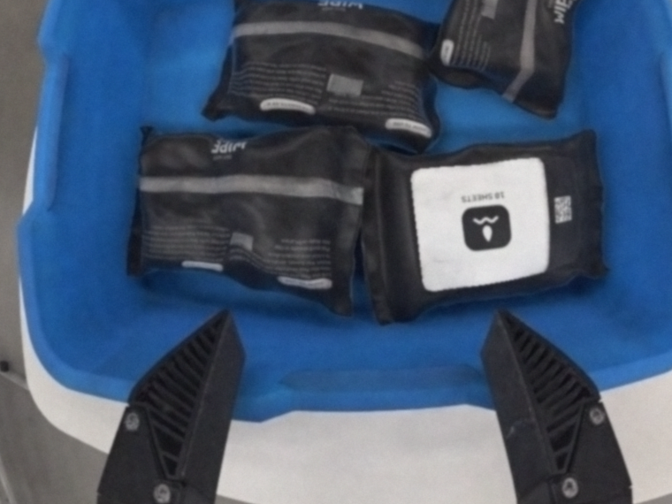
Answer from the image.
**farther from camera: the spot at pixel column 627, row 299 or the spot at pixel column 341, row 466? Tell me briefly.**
Looks like the spot at pixel column 341, row 466.

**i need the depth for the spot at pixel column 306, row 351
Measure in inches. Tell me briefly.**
Around 6.1 in.

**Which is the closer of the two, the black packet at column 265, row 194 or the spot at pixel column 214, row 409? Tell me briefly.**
It's the spot at pixel column 214, row 409.

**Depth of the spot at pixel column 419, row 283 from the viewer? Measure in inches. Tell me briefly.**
Looks like 6.4 in.

